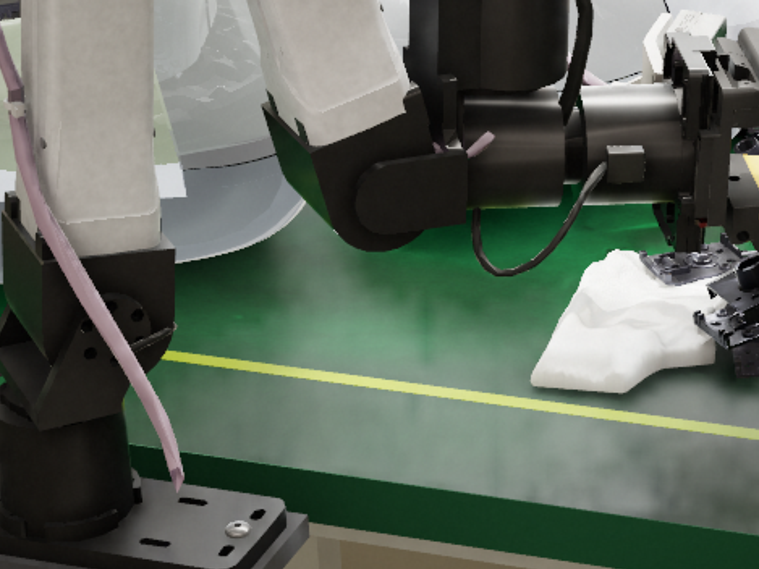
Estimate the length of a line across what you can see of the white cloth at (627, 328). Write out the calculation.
Real size ≈ 8.3 cm
Edge pixels: (563, 314), (715, 348)
Apparent size = sqrt((715 - 563)^2 + (348 - 314)^2) = 156 px
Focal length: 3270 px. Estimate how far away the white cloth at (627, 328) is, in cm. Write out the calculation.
Depth = focal length * real size / apparent size = 3270 * 8.3 / 156 = 174.0 cm
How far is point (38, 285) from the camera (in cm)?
145.7
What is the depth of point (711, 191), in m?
1.543
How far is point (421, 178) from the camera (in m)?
1.499
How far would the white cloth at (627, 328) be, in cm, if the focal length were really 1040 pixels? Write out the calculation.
Depth = focal length * real size / apparent size = 1040 * 8.3 / 156 = 55.3 cm
